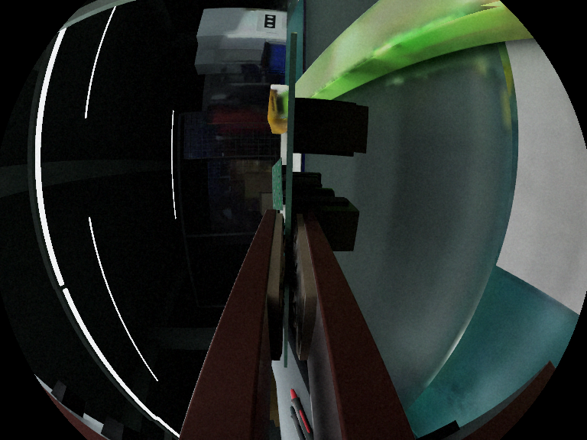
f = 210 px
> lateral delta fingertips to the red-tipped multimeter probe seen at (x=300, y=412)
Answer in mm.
11 mm to the right
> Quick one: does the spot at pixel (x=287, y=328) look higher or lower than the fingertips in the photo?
lower
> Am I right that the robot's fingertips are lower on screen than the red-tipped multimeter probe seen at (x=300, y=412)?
no
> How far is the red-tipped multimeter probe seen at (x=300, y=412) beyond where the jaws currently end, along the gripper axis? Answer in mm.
13 mm
